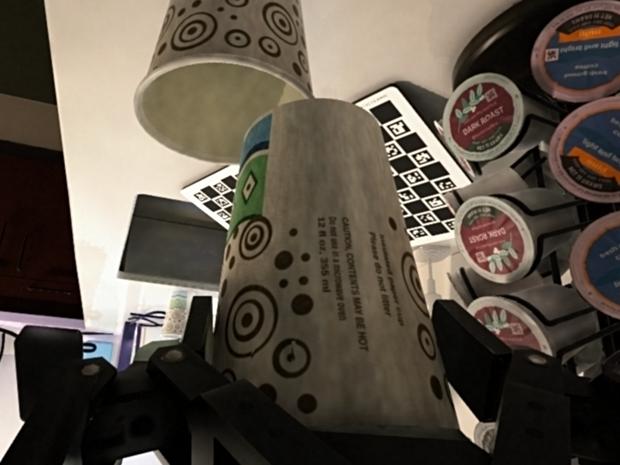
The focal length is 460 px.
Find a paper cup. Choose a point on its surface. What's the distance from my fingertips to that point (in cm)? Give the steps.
Where the fingertips would meet: pixel (316, 313), depth ≈ 17.0 cm
Paper cup: pixel (219, 26), depth ≈ 19.2 cm
Forward = object depth − fingertip depth = 19.2 − 17.0 = 2.2 cm
Right of the fingertips ≈ -3.7 cm
Down from the fingertips ≈ -11.5 cm
Straight-line distance = √(forward² + right² + down²) = √(2.2² + (-3.7)² + (-11.5)²) = 12.3 cm
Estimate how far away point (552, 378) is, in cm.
10.7
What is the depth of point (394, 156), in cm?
41.8
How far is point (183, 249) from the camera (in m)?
1.163
